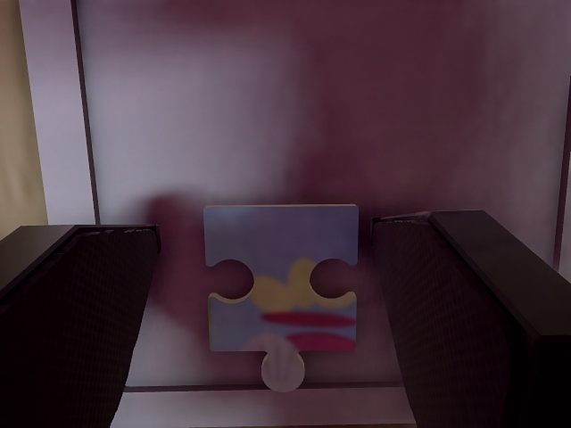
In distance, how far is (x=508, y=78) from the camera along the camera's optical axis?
0.082 meters

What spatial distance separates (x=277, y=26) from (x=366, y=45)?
0.055 ft

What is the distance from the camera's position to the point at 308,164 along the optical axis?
0.281 feet

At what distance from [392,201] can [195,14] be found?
51 mm

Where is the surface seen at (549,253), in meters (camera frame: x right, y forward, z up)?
(0.053, 0.089, -0.008)

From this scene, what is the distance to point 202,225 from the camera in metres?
0.088

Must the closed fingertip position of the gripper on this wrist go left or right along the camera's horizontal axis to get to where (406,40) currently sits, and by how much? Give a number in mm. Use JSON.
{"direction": "right", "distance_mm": 26}

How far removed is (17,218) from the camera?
0.091 metres

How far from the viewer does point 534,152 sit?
0.279ft

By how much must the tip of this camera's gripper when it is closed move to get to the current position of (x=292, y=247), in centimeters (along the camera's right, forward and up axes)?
(0.5, 0.0, -0.2)

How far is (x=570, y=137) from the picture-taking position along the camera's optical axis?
8.3cm

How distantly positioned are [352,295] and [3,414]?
0.208ft

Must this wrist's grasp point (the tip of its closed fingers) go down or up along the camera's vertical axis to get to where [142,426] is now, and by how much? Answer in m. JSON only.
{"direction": "down", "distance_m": 0.041}

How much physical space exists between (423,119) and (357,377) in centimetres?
5.5

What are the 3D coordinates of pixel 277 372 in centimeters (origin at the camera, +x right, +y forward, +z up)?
(-0.2, 9.2, -3.3)

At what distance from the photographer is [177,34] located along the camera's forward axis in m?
0.081

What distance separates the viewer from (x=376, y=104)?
0.273 ft

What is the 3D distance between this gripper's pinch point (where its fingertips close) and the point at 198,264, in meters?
0.016

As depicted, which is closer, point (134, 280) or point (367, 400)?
point (134, 280)

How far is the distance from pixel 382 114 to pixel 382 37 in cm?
1.4

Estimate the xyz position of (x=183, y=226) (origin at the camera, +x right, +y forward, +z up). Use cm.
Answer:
(-2.1, 8.8, -0.3)

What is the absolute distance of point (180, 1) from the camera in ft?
0.262

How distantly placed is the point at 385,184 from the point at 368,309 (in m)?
0.026
